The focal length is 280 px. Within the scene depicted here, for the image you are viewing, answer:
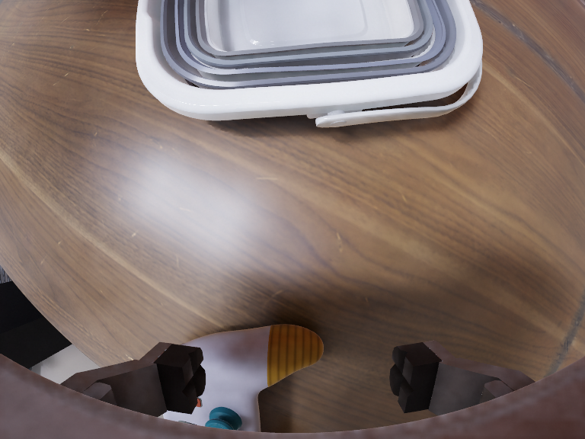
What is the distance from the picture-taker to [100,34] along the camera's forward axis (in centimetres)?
18.0

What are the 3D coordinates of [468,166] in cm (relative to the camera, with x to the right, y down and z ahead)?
(13.2, -4.0, 17.5)

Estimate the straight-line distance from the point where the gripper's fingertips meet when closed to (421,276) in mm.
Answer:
129

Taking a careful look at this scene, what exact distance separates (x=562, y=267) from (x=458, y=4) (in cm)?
24.9

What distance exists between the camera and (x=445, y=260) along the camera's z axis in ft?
0.58

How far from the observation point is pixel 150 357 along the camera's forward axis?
0.07 metres

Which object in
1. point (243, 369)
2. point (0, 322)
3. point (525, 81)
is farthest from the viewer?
point (0, 322)

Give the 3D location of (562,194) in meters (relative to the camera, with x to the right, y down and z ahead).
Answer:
(0.257, -0.024, 0.173)

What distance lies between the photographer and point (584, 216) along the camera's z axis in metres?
0.17

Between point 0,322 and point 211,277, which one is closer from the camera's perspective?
point 211,277

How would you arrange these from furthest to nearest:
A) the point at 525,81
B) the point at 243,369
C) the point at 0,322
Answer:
the point at 0,322 > the point at 525,81 > the point at 243,369

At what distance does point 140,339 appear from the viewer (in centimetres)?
18.1

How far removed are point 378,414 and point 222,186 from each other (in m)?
0.21

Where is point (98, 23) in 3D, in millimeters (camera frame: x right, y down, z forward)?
(-196, -198, 180)

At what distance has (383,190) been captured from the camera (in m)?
0.18

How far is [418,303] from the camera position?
17.7 centimetres

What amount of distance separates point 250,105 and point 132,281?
0.15m

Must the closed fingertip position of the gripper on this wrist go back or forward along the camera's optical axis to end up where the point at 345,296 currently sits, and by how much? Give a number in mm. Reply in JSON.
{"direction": "forward", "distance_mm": 95}

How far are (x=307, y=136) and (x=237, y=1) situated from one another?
13.6cm

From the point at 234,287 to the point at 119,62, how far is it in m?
0.21

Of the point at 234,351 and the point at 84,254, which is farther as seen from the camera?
the point at 84,254

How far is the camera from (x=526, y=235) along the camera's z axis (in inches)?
6.86

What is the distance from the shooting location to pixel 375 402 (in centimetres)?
17.8

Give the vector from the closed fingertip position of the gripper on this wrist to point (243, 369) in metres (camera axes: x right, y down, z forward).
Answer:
(-0.029, 0.033, 0.052)

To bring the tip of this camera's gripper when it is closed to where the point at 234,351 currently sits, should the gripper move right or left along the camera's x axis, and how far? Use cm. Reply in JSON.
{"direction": "left", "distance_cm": 3.4}

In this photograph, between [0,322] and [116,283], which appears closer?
[116,283]

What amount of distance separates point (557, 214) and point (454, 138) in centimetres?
13.9
